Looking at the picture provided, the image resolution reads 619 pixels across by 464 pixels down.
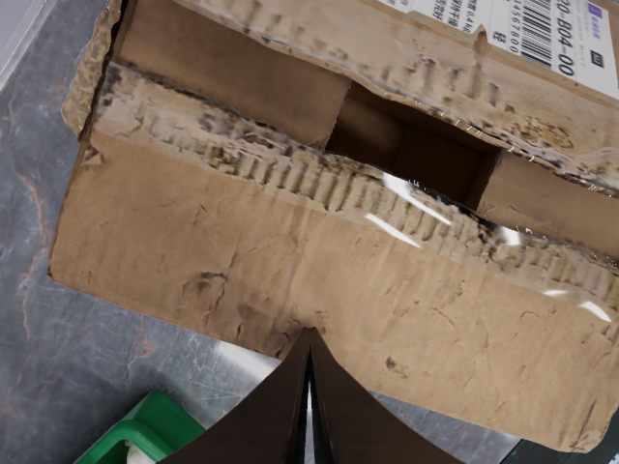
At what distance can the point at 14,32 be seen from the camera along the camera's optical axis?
0.906 ft

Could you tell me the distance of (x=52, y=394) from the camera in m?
0.309

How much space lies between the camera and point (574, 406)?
0.128 m

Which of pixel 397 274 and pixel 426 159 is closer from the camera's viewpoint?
pixel 397 274

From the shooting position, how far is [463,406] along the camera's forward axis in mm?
125

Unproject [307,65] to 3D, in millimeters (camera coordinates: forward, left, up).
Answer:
(112, 1, 68)

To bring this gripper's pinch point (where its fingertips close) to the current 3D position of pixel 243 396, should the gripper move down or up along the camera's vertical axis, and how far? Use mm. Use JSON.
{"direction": "down", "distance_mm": 149}

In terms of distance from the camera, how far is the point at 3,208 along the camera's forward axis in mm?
284

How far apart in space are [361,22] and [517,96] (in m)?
0.051

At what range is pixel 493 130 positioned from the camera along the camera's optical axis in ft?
0.252

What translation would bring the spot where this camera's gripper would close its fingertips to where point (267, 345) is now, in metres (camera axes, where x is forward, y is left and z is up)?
(0.001, 0.018, -0.006)

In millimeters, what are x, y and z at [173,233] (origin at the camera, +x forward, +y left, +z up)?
(110, 55, -1)

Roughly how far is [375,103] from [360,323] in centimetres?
22.9

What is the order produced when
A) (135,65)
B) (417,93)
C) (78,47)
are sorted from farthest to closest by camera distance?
1. (78,47)
2. (135,65)
3. (417,93)

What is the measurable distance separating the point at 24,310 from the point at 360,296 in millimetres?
383

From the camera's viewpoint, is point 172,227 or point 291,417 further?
point 172,227

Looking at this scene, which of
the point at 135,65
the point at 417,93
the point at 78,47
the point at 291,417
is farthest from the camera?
the point at 78,47

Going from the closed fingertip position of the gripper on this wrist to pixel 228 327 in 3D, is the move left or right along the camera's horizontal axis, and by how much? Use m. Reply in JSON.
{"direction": "left", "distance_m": 0.034}

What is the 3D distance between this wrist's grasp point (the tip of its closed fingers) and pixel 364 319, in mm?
25

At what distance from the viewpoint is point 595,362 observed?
4.89 inches

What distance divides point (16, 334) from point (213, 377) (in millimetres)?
219

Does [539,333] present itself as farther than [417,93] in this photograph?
Yes

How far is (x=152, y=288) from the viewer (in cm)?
11.3

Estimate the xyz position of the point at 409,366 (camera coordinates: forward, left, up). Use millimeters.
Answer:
(121, -44, -60)

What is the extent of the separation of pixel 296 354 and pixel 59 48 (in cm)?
37.5

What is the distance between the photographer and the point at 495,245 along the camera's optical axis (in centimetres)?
11.8

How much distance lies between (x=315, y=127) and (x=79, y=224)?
10.2 cm
